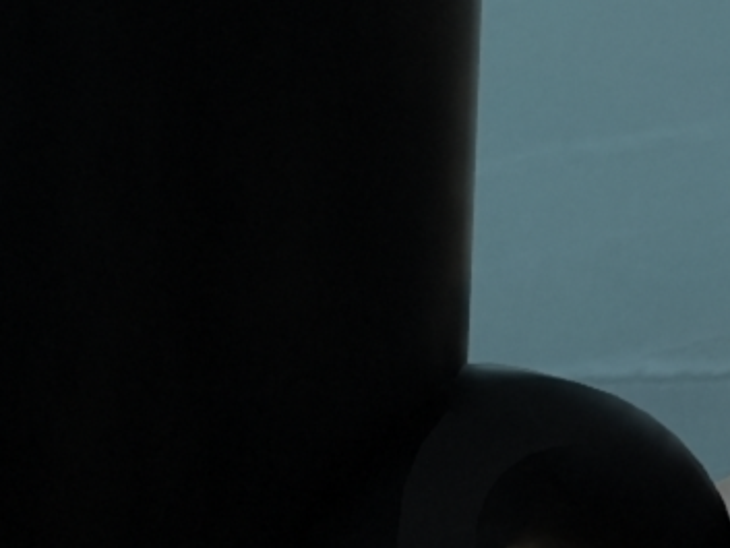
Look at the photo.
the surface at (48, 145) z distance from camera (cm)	6.0
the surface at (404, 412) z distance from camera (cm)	6.6
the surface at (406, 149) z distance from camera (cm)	6.2
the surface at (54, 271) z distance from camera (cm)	6.2
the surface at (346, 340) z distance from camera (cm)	6.3
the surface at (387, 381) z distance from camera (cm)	6.5
